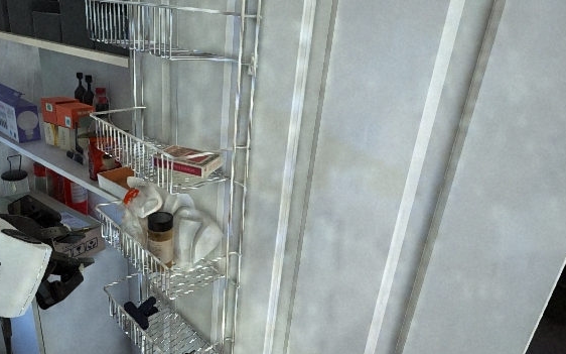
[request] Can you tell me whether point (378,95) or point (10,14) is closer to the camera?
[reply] Point (378,95) is in front.
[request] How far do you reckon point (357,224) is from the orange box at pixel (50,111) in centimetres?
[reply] 125.2 centimeters or so.
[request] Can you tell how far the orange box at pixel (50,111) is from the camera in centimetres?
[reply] Around 130.5 centimeters.
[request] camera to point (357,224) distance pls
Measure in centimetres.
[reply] Close to 49.0 centimeters.
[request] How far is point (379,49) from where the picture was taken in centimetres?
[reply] Point (379,49) sits about 41.9 centimeters away.
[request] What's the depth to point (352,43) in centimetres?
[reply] About 43.8 centimeters from the camera.
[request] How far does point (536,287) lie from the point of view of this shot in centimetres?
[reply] I'd say 36.6 centimeters.
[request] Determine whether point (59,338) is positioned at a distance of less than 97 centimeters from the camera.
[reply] No
